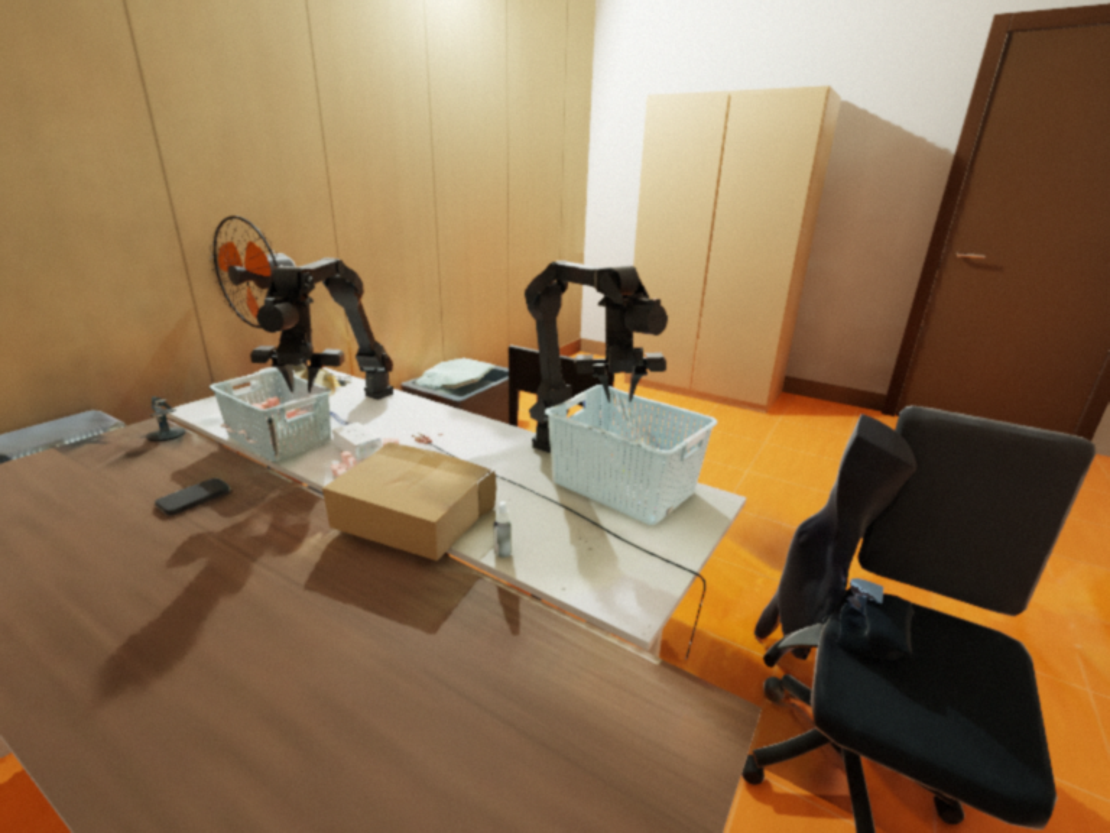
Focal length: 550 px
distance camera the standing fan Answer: 1.851 metres
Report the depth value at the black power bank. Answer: 1.202 metres
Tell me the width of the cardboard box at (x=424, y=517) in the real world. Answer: 0.279 metres
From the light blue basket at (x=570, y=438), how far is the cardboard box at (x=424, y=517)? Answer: 0.356 metres
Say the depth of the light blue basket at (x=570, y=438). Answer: 1.168 metres
